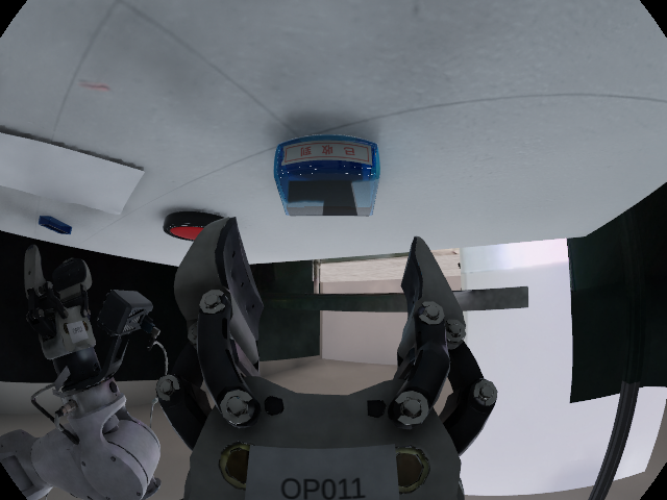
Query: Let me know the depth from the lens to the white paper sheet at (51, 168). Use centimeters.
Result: ~9.7 centimeters.
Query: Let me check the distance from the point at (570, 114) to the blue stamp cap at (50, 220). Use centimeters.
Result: ~42.1 centimeters.
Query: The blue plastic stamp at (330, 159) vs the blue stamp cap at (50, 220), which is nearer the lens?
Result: The blue plastic stamp.
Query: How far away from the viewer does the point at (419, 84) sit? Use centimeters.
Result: ~7.6 centimeters.
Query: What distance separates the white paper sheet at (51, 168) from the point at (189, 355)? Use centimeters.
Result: ~15.2 centimeters.
